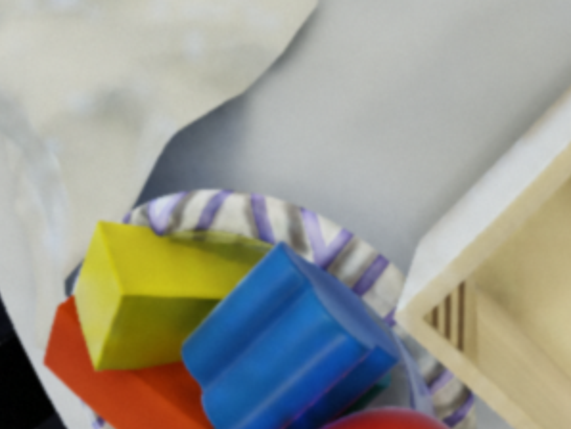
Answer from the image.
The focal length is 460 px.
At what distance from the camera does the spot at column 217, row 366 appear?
0.107 m.
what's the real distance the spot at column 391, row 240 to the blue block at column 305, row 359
0.065 m.
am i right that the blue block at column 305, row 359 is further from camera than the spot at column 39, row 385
No.
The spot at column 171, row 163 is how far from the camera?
0.171 m.
